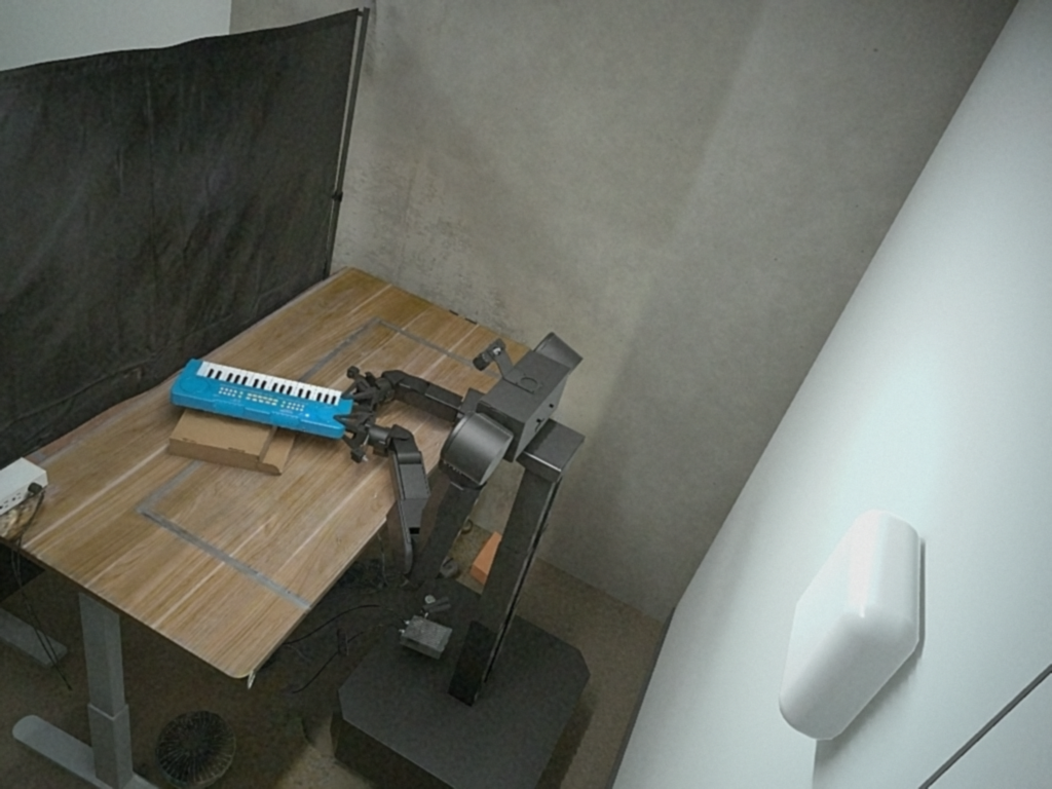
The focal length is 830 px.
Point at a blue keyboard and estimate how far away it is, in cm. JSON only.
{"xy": [286, 396], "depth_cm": 211.6}
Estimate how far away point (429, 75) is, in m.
2.481
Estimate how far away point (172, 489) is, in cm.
194.9
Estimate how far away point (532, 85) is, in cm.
236.8
